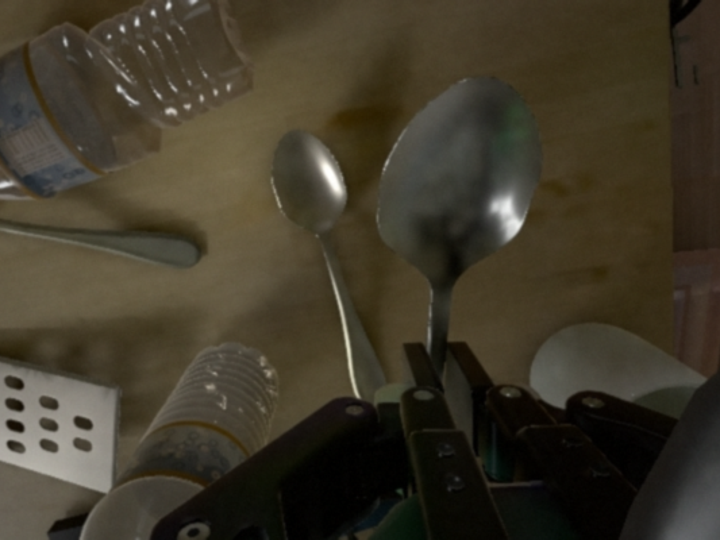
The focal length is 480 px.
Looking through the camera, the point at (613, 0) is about 11.0 inches away.
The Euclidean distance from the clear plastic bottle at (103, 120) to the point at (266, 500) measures 8.5 inches.
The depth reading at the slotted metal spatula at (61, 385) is 12.0 inches.
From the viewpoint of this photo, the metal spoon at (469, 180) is 5.3 inches away.
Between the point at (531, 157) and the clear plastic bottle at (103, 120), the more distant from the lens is the clear plastic bottle at (103, 120).
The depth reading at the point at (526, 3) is 10.9 inches.
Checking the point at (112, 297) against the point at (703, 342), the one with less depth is the point at (112, 297).
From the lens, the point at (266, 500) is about 3.4 inches away.
